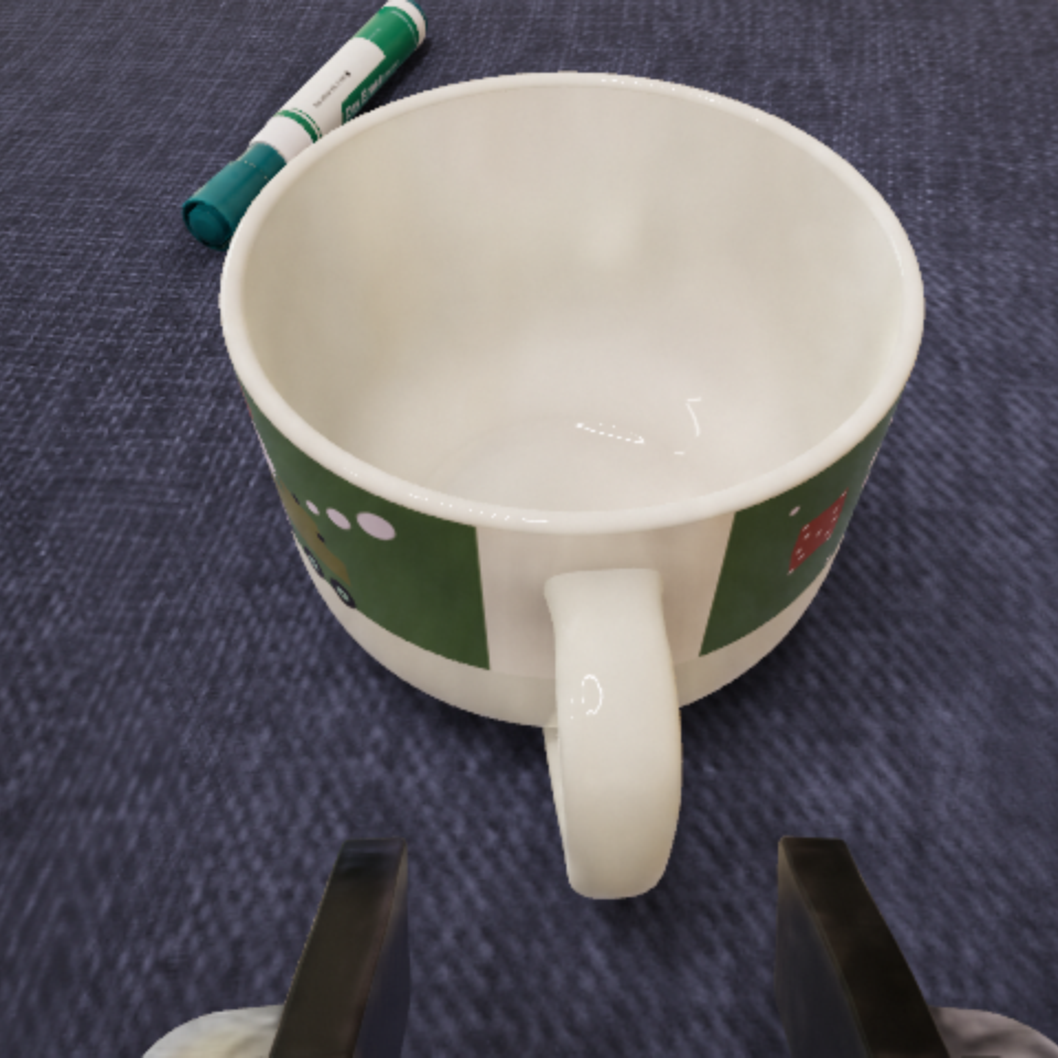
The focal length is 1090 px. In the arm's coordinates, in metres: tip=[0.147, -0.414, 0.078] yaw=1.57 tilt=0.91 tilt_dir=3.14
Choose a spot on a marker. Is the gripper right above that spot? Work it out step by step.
Marker: pixel (406, 18)
Spot straight below the gripper: below the image
Error right in the image ≈ -0.056 m
Error up in the image ≈ 0.332 m
Image right, in the arm's axes = (cos(yaw), sin(yaw)) = (cos(1.57), sin(1.57)) = (0.001, 1.000)
Image up, in the arm's axes = (-sin(yaw), cos(yaw)) = (-1.000, 0.001)
Move = error right × image right + error up × image up = -0.056 × (0.001, 1.000) + 0.332 × (-1.000, 0.001) = (-0.332, -0.056) m
Target = tip + move = (0.147, -0.414) + (-0.332, -0.056) = (-0.185, -0.470) m
Distance to move = √((-0.332)² + (-0.056)²) = 0.337 m
Lined up (within 0.02 m)? 0.337 ≥ 0.02, so no
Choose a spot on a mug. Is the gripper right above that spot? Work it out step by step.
Mug: pixel (708, 391)
Spot straight below the gripper: below the image
Error right in the image ≈ 0.033 m
Error up in the image ≈ 0.143 m
Image right, in the arm's axes = (cos(yaw), sin(yaw)) = (cos(1.57), sin(1.57)) = (0.001, 1.000)
Image up, in the arm's axes = (-sin(yaw), cos(yaw)) = (-1.000, 0.001)
Move = error right × image right + error up × image up = 0.033 × (0.001, 1.000) + 0.143 × (-1.000, 0.001) = (-0.143, 0.033) m
Target = tip + move = (0.147, -0.414) + (-0.143, 0.033) = (0.004, -0.381) m
Distance to move = √((-0.143)² + 0.033²) = 0.147 m
Lined up (within 0.02 m)? 0.147 ≥ 0.02, so no
